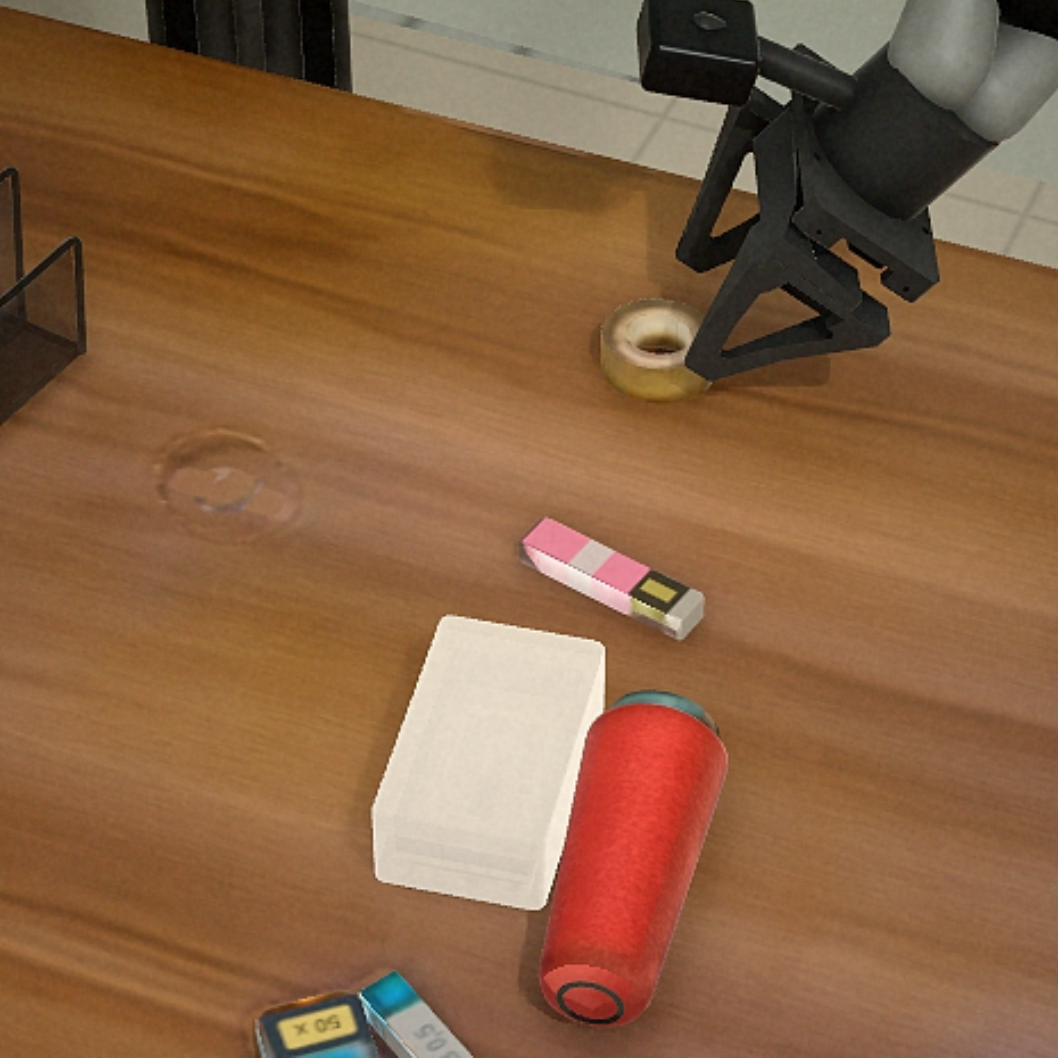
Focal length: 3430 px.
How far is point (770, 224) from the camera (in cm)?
128.7
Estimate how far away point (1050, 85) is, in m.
1.289
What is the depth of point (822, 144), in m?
1.298
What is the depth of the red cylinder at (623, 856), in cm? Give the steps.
Physical span ≈ 4.6 cm
Edge pixels: (564, 837), (691, 879)
Span in the image = √((691 − 564)² + (879 − 837)²) = 134 px
Depth = focal length × physical span / span in the image = 3430 × 4.6 / 134 = 117.7 cm
